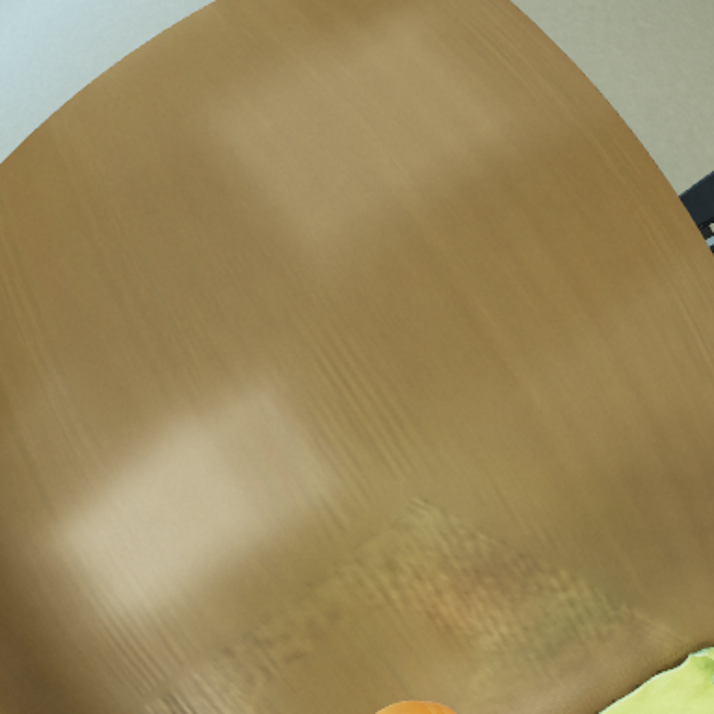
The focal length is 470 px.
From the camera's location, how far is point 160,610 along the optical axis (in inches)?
6.23

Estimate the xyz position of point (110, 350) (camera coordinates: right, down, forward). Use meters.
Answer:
(-0.097, -0.006, 0.171)

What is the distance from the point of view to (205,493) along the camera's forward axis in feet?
0.531

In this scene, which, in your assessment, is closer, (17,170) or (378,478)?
(378,478)

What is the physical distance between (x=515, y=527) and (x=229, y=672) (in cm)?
12.7

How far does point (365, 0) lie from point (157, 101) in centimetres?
10.3

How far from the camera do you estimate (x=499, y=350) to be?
0.521 feet

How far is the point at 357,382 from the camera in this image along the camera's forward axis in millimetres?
161

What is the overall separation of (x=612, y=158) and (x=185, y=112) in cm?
17.7

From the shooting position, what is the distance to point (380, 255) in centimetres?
16.6

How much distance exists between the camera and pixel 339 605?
153 mm

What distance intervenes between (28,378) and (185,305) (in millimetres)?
83

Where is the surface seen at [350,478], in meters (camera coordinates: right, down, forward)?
(-0.002, 0.042, 0.158)

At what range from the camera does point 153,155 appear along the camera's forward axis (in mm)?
180

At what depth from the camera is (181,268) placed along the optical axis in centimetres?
17.2

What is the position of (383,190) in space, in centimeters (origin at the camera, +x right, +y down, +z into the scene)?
(0.9, -6.2, 16.9)

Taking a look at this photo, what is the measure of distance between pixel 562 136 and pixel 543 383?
4.02 inches

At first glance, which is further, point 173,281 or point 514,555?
point 173,281

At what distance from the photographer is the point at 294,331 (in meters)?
0.165

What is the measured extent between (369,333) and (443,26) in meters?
0.147

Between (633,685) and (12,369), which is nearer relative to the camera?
(633,685)
